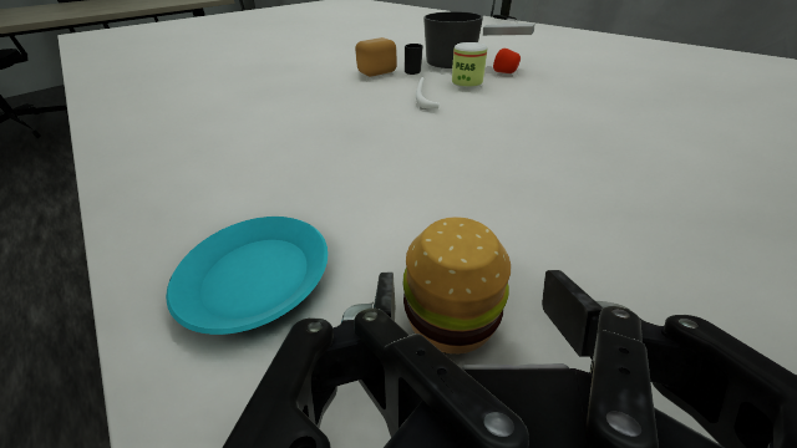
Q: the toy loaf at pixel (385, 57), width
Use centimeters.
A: Something like 6.5 cm.
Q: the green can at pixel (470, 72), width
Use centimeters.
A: Something like 4.4 cm.
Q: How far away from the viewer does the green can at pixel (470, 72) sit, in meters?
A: 0.463 m, roughly.
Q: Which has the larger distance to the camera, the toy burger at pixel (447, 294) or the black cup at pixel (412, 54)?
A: The black cup, it's more distant.
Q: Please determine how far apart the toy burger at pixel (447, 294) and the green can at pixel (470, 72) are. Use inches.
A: 16.1 in or so.
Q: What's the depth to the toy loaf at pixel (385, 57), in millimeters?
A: It's roughly 516 mm from the lens.
